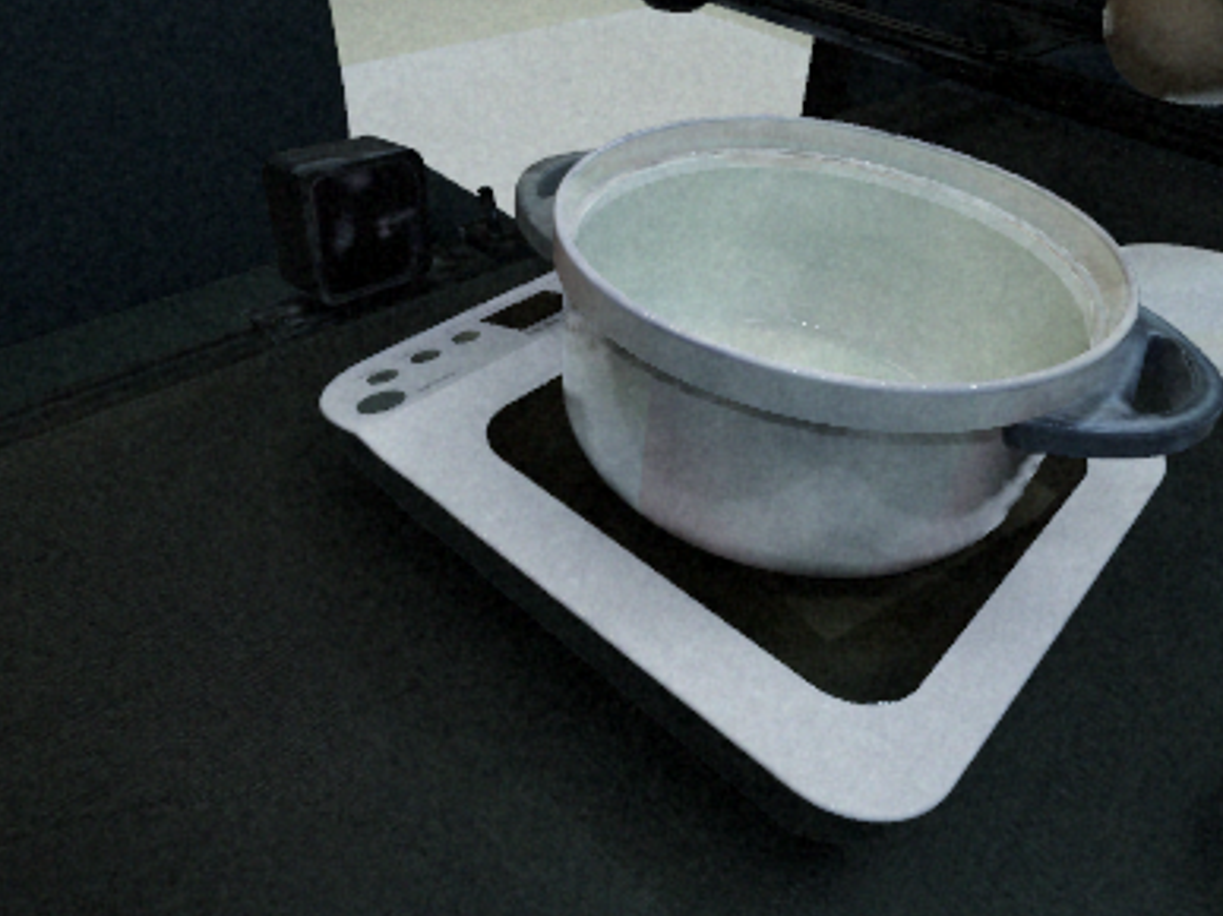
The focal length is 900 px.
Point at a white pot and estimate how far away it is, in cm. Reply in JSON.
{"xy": [911, 295], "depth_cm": 23.9}
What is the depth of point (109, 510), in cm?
23.8
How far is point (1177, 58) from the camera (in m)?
0.23
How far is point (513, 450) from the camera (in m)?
0.21
